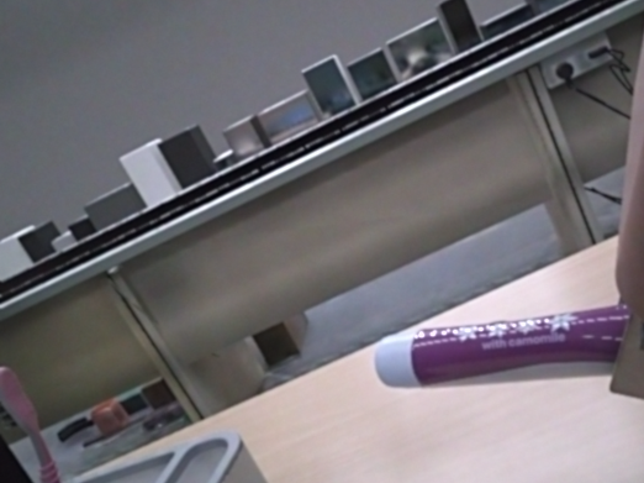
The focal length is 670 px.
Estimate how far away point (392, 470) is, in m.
0.44
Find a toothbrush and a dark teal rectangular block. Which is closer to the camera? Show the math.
Toothbrush: at (15, 410), depth: about 34.0 cm
Dark teal rectangular block: at (331, 89), depth: about 171.3 cm
Depths: 34.0 < 171.3
Closer: toothbrush
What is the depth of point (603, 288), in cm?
53.1
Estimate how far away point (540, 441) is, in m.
0.40
